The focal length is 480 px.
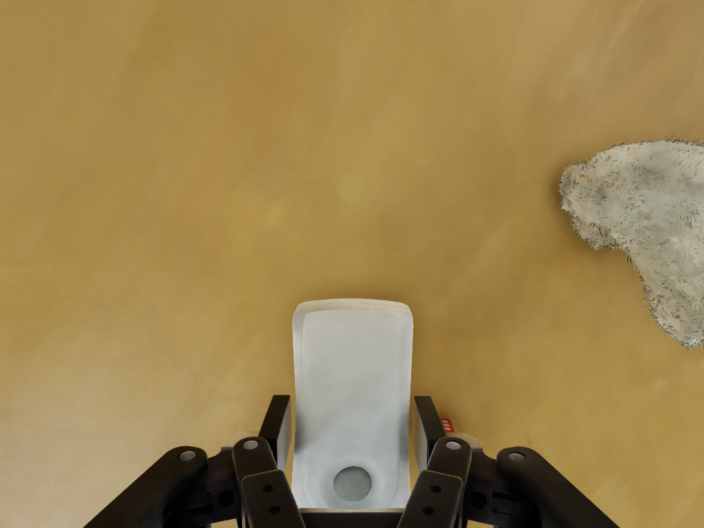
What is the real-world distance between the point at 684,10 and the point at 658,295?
13.9 cm

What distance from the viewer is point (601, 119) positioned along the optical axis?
0.738ft

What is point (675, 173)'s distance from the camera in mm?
149

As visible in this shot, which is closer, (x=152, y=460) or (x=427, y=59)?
(x=427, y=59)

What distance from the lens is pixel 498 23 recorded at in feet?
0.715

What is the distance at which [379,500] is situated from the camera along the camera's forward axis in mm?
185

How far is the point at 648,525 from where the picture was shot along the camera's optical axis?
26.0cm

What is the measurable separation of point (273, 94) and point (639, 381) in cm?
23.2

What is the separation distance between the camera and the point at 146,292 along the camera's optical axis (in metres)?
0.240

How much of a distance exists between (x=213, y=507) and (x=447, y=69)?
20.0cm

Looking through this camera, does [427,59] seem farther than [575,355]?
No

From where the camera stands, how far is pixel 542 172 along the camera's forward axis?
0.229m

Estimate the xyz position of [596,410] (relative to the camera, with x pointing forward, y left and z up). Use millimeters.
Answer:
(249, -127, -76)

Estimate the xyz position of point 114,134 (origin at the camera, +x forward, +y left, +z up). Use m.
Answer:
(0.227, 0.112, 0.061)

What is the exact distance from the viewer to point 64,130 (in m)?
0.227

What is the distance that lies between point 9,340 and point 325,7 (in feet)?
0.741
